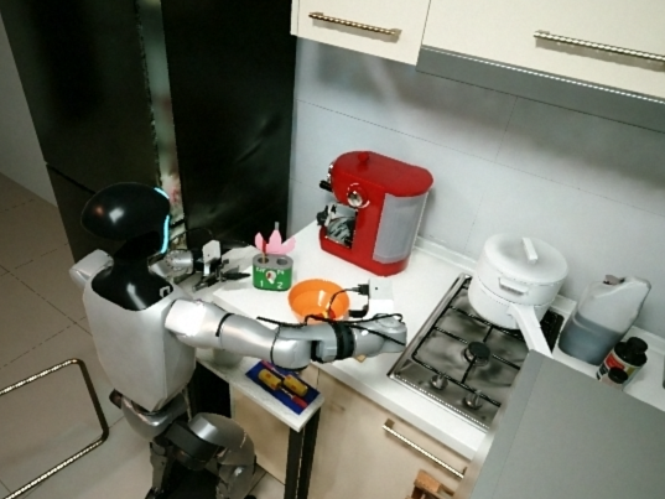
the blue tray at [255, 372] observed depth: 111.1 centimeters
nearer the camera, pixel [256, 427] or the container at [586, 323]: The container at [586, 323]
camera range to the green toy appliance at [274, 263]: 120.1 centimeters
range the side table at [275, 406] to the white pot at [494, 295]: 57.6 centimeters
